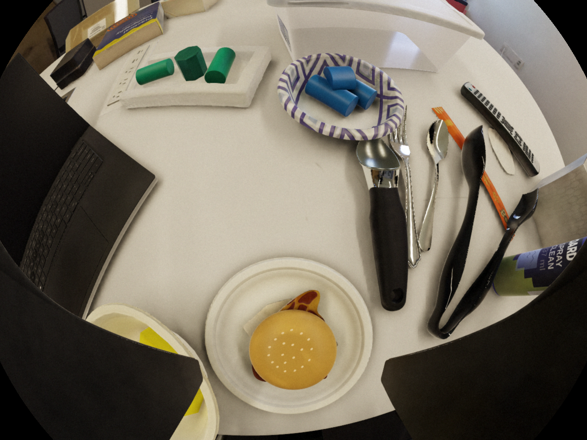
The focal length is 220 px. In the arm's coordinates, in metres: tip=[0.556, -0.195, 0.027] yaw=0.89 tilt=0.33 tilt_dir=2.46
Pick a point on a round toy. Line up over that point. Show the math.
Round toy: at (286, 337)
Where the gripper would land: (292, 330)
Gap right in the image ≈ -0.005 m
Gap up in the image ≈ -0.005 m
Image right, in the arm's axes = (cos(yaw), sin(yaw)) = (cos(0.89), sin(0.89)) = (0.629, 0.777)
Image up, in the arm's axes = (-sin(yaw), cos(yaw)) = (-0.777, 0.629)
Move = gap right × image right + gap up × image up = -0.005 × (0.629, 0.777) + (-0.005) × (-0.777, 0.629) = (0.001, -0.007) m
New position = tip + move = (0.556, -0.195) + (0.001, -0.007) = (0.557, -0.202) m
Length of the move = √(0.001² + (-0.007)²) = 0.007 m
Lined up already (within 0.02 m)? 0.007 < 0.02, so yes
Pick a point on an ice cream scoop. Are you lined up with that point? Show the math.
Ice cream scoop: at (390, 249)
Where the gripper would land: (292, 330)
Gap right in the image ≈ 0.086 m
Gap up in the image ≈ 0.063 m
Image right, in the arm's axes = (cos(yaw), sin(yaw)) = (cos(0.89), sin(0.89)) = (0.629, 0.777)
Image up, in the arm's axes = (-sin(yaw), cos(yaw)) = (-0.777, 0.629)
Move = gap right × image right + gap up × image up = 0.086 × (0.629, 0.777) + 0.063 × (-0.777, 0.629) = (0.005, 0.106) m
New position = tip + move = (0.556, -0.195) + (0.005, 0.106) = (0.561, -0.089) m
Length of the move = √(0.005² + 0.106²) = 0.106 m
Lined up (within 0.02 m)? 0.106 ≥ 0.02, so no
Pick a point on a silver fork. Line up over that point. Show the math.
Silver fork: at (403, 147)
Where the gripper would land: (292, 330)
Gap right in the image ≈ 0.130 m
Gap up in the image ≈ 0.184 m
Image right, in the arm's axes = (cos(yaw), sin(yaw)) = (cos(0.89), sin(0.89)) = (0.629, 0.777)
Image up, in the arm's axes = (-sin(yaw), cos(yaw)) = (-0.777, 0.629)
Move = gap right × image right + gap up × image up = 0.130 × (0.629, 0.777) + 0.184 × (-0.777, 0.629) = (-0.061, 0.217) m
New position = tip + move = (0.556, -0.195) + (-0.061, 0.217) = (0.495, 0.022) m
Length of the move = √((-0.061)² + 0.217²) = 0.225 m
Lined up already (within 0.02 m)? 0.225 ≥ 0.02, so no
